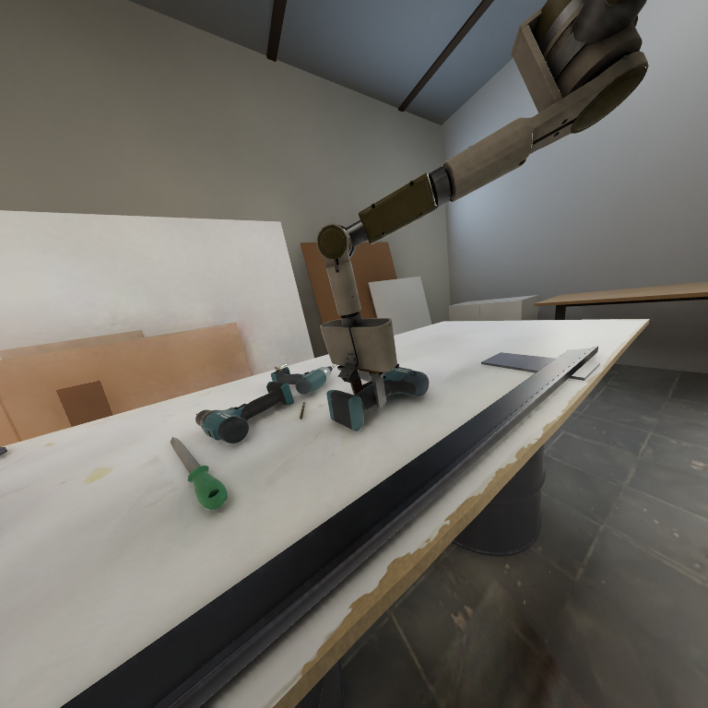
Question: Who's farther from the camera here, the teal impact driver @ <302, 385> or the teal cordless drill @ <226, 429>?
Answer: teal impact driver

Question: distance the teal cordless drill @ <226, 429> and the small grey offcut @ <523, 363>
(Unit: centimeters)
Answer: 70.8

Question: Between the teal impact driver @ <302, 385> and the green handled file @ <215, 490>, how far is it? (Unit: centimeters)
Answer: 30.1

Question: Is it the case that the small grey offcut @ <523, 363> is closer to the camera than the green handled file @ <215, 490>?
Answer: nope

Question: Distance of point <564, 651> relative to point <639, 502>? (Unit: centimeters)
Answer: 77.2

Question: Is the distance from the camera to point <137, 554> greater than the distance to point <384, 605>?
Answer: yep

